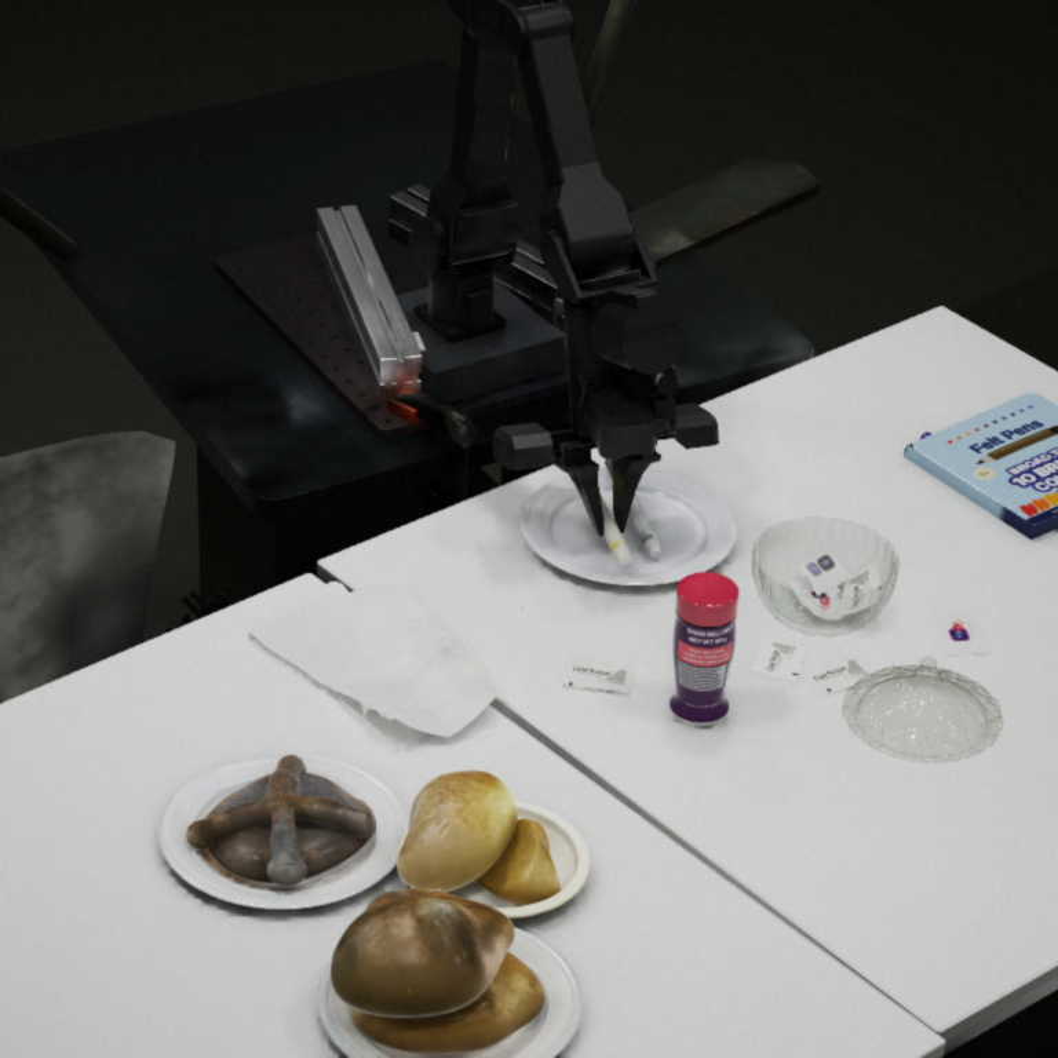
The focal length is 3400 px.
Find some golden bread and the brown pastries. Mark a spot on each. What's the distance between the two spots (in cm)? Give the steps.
Golden bread: pixel (459, 834), depth ≈ 250.6 cm
Brown pastries: pixel (383, 966), depth ≈ 236.7 cm
Difference across the image ≈ 9.4 cm
Depth difference = 250.6 - 236.7 = 13.9 cm
Total distance = √(difference across the image² + depth difference²) = √(9.4² + 13.9²) = 16.8 cm
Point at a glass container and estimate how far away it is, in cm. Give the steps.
Position in the image: (857, 543)
Edges: (752, 577), (896, 577)
Span in pixels = 896 - 752 = 144 px
True span ≈ 12.0 cm
Depth = focal length · true span / span in pixels = 3400 · 12.0 / 144 = 283.3 cm
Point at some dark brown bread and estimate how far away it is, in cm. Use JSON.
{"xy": [324, 818], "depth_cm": 256.0}
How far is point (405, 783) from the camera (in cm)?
266.3
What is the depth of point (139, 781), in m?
2.653
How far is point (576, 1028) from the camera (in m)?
2.414
